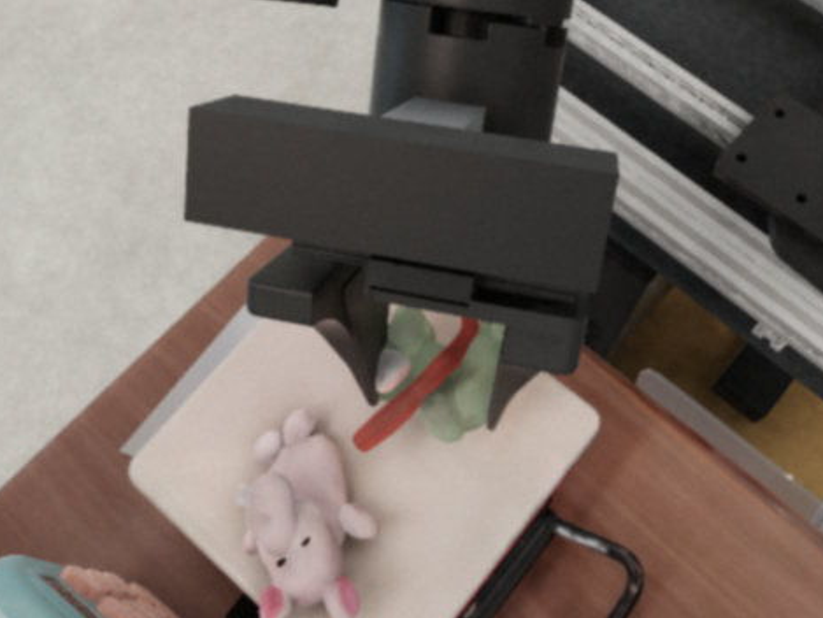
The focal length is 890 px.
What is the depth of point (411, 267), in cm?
23.8
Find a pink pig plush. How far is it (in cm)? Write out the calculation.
Pixel: (290, 513)
Edges: (292, 412), (321, 600)
Span in pixels = sqrt((321 - 292)^2 + (600 - 412)^2) = 190 px
Real span: about 7.4 cm
Depth = focal length * real span / span in pixels = 890 * 7.4 / 190 = 34.7 cm
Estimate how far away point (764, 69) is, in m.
0.607
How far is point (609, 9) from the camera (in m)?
0.631
